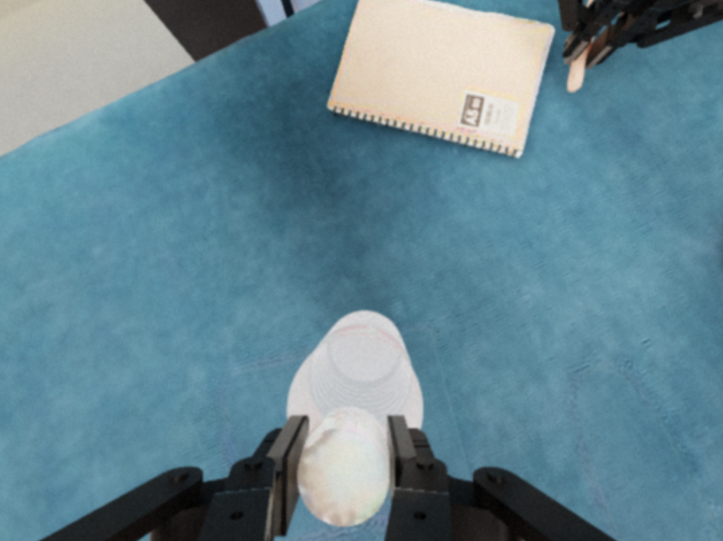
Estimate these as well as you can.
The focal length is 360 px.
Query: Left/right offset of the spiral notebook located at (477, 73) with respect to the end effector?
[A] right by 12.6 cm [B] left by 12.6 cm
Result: A
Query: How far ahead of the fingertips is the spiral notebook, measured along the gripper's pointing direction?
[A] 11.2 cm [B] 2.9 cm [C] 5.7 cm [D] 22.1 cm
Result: D
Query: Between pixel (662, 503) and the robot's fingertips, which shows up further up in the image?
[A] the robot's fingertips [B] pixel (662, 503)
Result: A
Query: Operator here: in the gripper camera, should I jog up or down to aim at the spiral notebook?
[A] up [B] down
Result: A
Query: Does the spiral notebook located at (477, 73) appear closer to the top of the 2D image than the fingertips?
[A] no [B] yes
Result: B
